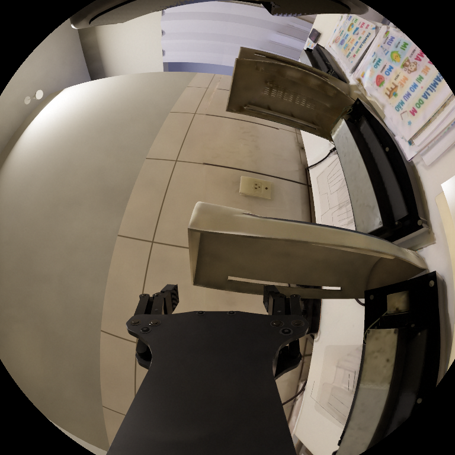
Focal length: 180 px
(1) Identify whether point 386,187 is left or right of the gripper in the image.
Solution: right
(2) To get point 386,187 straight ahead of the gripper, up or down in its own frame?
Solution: up
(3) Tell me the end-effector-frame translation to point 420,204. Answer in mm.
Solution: 342 right / 93 up / 41 forward
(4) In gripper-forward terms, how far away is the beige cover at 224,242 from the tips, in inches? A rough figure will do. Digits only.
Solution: 5
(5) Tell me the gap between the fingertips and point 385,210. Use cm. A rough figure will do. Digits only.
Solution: 30
